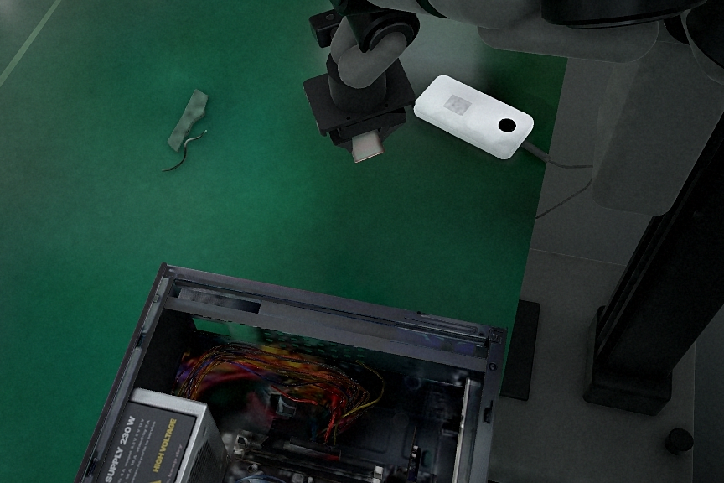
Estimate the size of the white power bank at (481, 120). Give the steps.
Actual size ≈ 14.9 cm
Edges: (424, 91), (522, 141)
Apparent size = sqrt((522 - 424)^2 + (141 - 91)^2) = 110 px
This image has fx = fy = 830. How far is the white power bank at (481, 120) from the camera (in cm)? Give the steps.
Distance = focal length * actual size / apparent size = 830 * 14.9 / 110 = 112.4 cm
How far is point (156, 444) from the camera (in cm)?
73.7
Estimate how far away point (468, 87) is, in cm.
112.4
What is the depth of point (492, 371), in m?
0.75
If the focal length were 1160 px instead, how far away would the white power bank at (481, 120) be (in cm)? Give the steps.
Distance = focal length * actual size / apparent size = 1160 * 14.9 / 110 = 157.1 cm
